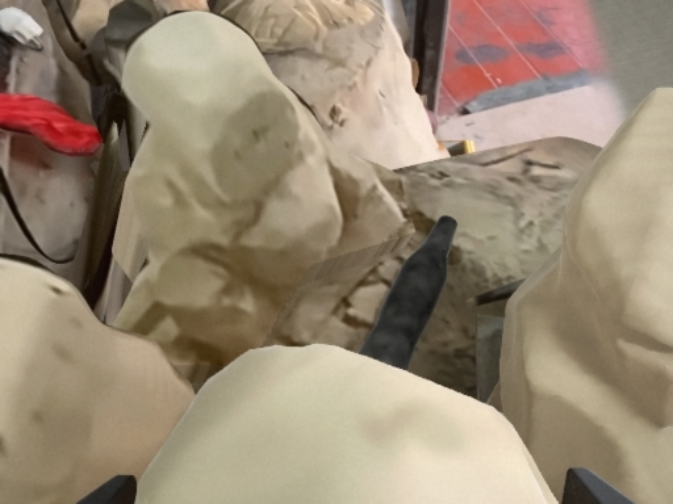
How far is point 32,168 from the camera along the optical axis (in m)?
0.623

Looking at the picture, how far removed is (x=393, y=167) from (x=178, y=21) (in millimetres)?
444

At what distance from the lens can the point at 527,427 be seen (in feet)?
0.623

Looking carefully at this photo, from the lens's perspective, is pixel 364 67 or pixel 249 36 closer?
pixel 249 36

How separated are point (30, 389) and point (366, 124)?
53.4 cm

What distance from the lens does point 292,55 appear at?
0.656m

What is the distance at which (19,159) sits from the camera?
1.994ft

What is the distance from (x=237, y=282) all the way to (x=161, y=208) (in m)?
0.045

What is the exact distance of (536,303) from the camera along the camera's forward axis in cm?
18.1

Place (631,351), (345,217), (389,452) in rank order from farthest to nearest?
(345,217) → (631,351) → (389,452)

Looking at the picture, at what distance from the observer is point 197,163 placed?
276 mm

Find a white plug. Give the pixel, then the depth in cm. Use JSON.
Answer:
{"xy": [23, 30], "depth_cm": 68.5}

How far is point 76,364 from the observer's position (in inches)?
8.24

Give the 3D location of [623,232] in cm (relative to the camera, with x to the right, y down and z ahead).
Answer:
(5.9, -0.4, 14.0)

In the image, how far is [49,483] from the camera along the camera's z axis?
8.27 inches

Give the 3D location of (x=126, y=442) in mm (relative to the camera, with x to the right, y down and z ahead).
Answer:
(-66, 60, 215)

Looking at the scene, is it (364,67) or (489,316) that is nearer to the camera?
(489,316)

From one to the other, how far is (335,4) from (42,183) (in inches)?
12.87
